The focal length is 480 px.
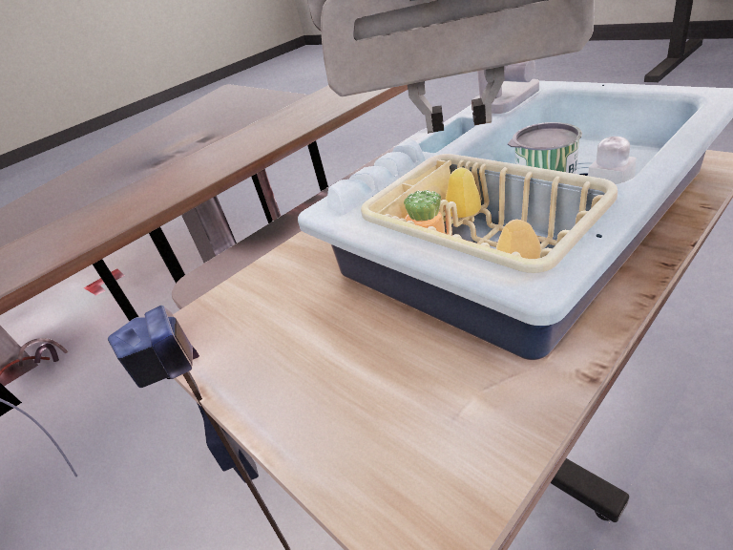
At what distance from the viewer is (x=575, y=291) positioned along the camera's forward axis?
1.022ft

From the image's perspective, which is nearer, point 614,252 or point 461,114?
point 614,252

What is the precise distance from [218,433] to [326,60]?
0.33m

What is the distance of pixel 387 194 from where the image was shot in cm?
45.3

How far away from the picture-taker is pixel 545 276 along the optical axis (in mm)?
325

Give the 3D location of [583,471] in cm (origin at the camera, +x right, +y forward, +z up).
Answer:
(42.1, 94.6, -38.1)

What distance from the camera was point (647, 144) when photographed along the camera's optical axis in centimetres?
55.0

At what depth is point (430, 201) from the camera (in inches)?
16.13

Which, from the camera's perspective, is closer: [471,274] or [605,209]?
[471,274]

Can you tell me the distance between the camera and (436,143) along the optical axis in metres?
0.57

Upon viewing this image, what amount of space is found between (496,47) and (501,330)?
0.698ft

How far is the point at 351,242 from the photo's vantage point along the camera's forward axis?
0.41 m

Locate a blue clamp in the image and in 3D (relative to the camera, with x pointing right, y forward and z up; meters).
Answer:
(151,336), at (-0.167, 0.373, -0.048)

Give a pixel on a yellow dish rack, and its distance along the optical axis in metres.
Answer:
(384, 213), 0.431 metres

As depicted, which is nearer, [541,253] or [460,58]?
[541,253]

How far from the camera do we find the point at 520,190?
44.6 centimetres

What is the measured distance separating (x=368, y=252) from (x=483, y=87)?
30.1 centimetres

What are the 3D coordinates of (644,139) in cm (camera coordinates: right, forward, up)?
(31.5, 55.3, 15.3)

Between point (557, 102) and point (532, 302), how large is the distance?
1.300ft
